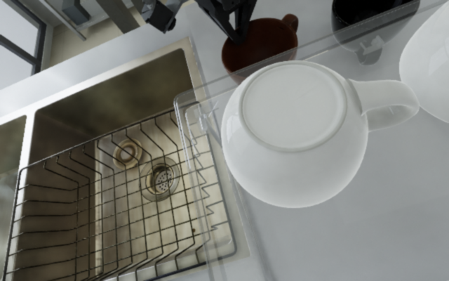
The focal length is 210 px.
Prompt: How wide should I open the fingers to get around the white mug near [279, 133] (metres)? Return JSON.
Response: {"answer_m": 0.091}

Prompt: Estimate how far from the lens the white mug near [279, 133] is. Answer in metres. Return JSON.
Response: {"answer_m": 0.115}

